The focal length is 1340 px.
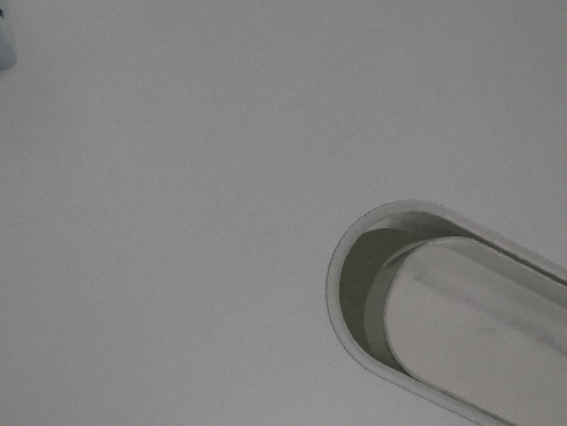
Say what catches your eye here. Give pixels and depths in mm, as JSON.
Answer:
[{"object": "recessed slot insert", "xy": [429, 304], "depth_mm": 509}]

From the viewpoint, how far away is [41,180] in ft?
1.491

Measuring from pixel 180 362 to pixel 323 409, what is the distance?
53 mm

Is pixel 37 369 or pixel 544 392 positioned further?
pixel 544 392

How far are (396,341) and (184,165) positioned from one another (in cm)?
10.8

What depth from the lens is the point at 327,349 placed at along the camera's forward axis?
1.551ft

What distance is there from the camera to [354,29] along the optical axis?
0.484 meters

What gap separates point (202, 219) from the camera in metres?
0.466

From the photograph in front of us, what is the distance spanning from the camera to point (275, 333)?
46.9 cm

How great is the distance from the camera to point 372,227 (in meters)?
0.511

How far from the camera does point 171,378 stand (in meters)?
0.460

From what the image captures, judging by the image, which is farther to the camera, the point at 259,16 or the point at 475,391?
the point at 475,391

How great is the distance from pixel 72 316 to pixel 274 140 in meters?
0.093

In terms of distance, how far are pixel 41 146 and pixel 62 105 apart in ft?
0.052

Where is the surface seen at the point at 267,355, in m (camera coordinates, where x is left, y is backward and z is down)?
(0.005, -0.468, 0.050)

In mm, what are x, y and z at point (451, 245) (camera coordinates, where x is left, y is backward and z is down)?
(-64, -506, 12)

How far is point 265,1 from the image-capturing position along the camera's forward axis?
47.7 centimetres
